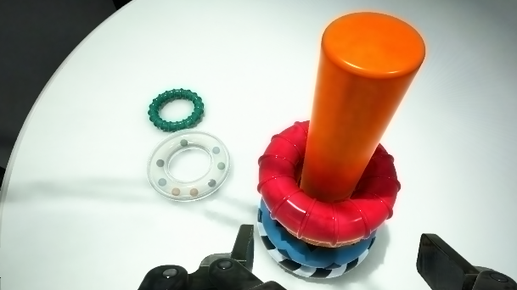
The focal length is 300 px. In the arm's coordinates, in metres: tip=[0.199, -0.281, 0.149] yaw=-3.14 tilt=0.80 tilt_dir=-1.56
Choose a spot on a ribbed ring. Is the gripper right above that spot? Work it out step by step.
Ribbed ring: at (379, 188)
Where the gripper would land: (317, 260)
Error right in the image ≈ 0.031 m
Error up in the image ≈ 0.032 m
Image right, in the arm's axes = (cos(yaw), sin(yaw)) = (cos(-3.14), sin(-3.14)) = (-1.000, -0.002)
Image up, in the arm's axes = (-sin(yaw), cos(yaw)) = (0.002, -1.000)
Move = error right · image right + error up · image up = 0.031 · (-1.000, -0.002) + 0.032 · (0.002, -1.000) = (-0.031, -0.032) m
New position = tip + move = (0.199, -0.281) + (-0.031, -0.032) = (0.168, -0.313) m
Distance to move = √((-0.031)² + (-0.032)²) = 0.045 m
Lined up (within 0.02 m)? 0.045 ≥ 0.02, so no
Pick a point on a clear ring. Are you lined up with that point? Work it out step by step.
Clear ring: at (201, 141)
Where the gripper would land: (317, 260)
Error right in the image ≈ -0.112 m
Error up in the image ≈ 0.123 m
Image right, in the arm's axes = (cos(yaw), sin(yaw)) = (cos(-3.14), sin(-3.14)) = (-1.000, -0.002)
Image up, in the arm's axes = (-sin(yaw), cos(yaw)) = (0.002, -1.000)
Move = error right · image right + error up · image up = -0.112 · (-1.000, -0.002) + 0.123 · (0.002, -1.000) = (0.112, -0.123) m
New position = tip + move = (0.199, -0.281) + (0.112, -0.123) = (0.311, -0.404) m
Distance to move = √(0.112² + (-0.123)²) = 0.166 m
Lined up (within 0.02 m)? 0.166 ≥ 0.02, so no
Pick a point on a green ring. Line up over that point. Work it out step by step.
Green ring: at (153, 109)
Where the gripper would land: (317, 260)
Error right in the image ≈ -0.177 m
Error up in the image ≈ 0.171 m
Image right, in the arm's axes = (cos(yaw), sin(yaw)) = (cos(-3.14), sin(-3.14)) = (-1.000, -0.002)
Image up, in the arm's axes = (-sin(yaw), cos(yaw)) = (0.002, -1.000)
Move = error right · image right + error up · image up = -0.177 · (-1.000, -0.002) + 0.171 · (0.002, -1.000) = (0.177, -0.171) m
New position = tip + move = (0.199, -0.281) + (0.177, -0.171) = (0.376, -0.452) m
Distance to move = √(0.177² + (-0.171)²) = 0.246 m
Already lined up (within 0.02 m)? 0.246 ≥ 0.02, so no
